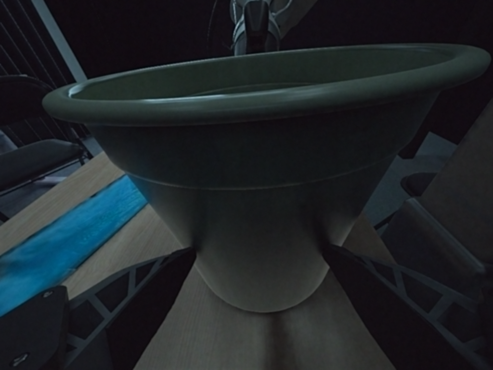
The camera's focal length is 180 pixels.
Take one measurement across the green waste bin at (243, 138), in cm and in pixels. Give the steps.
Real size ≈ 25.8 cm
Edges: (263, 53), (291, 306)
Apparent size = √((291 − 263)² + (306 − 53)²) = 255 px
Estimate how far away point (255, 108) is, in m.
0.037
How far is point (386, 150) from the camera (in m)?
0.065
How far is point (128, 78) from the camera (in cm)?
14.6
